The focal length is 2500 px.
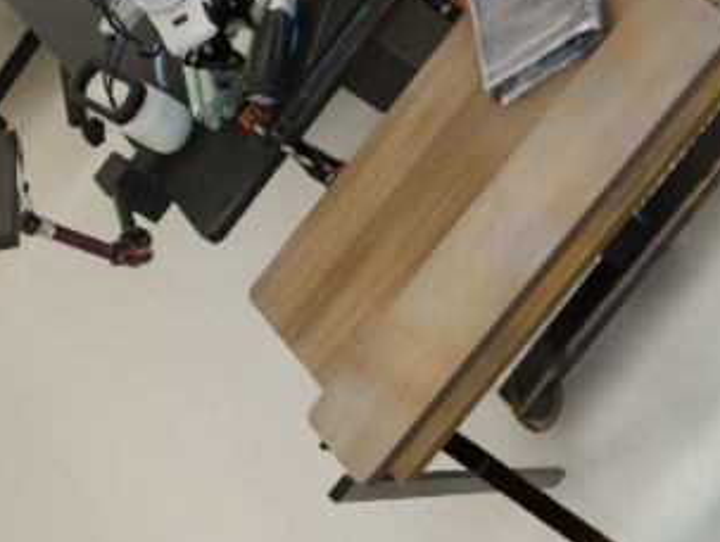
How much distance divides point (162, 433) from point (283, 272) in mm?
1281

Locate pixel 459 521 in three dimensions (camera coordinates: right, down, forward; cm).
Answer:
(14.9, 37.6, 376.0)

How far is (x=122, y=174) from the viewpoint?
130.39 inches

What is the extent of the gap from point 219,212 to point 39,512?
1452mm

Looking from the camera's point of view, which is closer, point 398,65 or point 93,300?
point 398,65

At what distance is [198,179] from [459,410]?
63.4cm

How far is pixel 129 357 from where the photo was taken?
4.520 m

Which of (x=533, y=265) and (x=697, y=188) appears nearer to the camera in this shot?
(x=533, y=265)

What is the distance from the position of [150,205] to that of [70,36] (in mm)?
434

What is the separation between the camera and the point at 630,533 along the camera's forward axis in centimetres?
351.9

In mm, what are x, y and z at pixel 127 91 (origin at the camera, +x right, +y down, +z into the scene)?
(-309, -238, 3307)

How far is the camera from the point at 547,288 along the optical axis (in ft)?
9.161

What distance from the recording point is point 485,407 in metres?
3.827

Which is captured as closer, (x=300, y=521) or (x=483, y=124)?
(x=483, y=124)

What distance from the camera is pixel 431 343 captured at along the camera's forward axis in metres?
2.689

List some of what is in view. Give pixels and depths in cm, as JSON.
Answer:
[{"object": "white rounded container", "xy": [141, 110], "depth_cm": 327.2}, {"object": "gray towel", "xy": [531, 24], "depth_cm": 297.0}]

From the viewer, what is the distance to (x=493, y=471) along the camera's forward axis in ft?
10.435

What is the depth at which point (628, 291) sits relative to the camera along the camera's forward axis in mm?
3633
